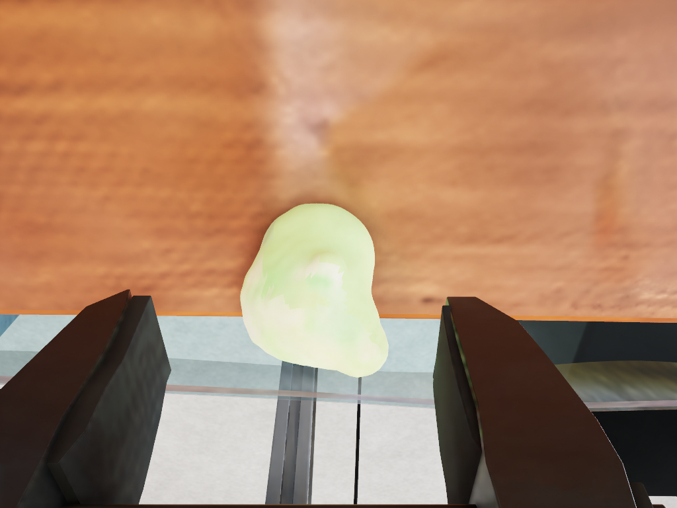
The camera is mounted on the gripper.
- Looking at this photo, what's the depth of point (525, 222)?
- roughly 131 millimetres
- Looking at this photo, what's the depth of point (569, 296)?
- roughly 144 millimetres
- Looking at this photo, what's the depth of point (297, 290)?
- roughly 110 millimetres
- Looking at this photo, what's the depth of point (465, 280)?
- roughly 141 millimetres
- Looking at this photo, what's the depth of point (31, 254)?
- roughly 138 millimetres
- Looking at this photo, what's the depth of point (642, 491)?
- roughly 74 millimetres
